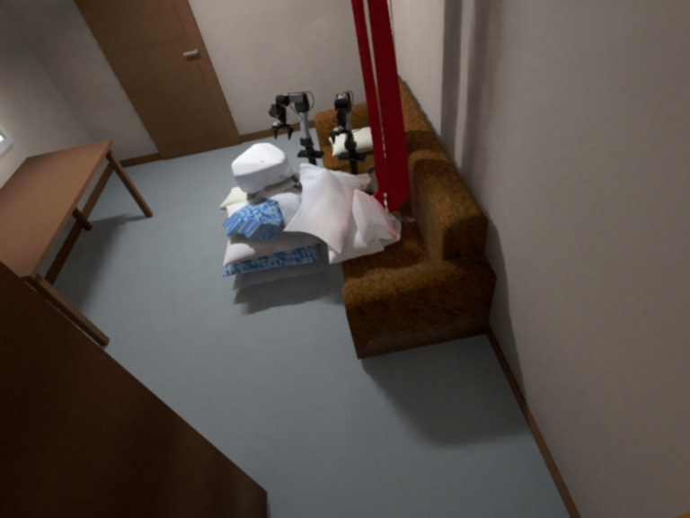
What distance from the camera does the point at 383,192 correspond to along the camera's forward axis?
2.274 m

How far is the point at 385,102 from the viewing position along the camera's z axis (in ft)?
6.725

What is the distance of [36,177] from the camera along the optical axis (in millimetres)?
2877

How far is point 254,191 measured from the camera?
9.784 feet

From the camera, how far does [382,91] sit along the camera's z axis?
6.578 ft

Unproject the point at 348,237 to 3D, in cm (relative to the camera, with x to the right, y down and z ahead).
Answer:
(1.9, -12.8, 234.9)

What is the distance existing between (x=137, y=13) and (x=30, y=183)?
67.95 inches

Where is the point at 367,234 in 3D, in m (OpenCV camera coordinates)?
(0.130, -0.146, 2.294)

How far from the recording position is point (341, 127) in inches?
96.25

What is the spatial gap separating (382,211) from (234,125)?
2626mm

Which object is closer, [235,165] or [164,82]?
[235,165]

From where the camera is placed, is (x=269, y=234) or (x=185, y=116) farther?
(x=185, y=116)

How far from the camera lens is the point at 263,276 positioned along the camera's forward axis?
2.743m

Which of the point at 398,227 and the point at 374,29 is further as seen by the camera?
the point at 398,227

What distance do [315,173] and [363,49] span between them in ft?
2.932

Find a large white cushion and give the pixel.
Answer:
(262,173)

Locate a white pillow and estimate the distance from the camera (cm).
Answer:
[323, 209], 238.1 cm

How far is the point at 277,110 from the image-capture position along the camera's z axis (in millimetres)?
2547

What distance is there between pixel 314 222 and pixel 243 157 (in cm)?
69.6
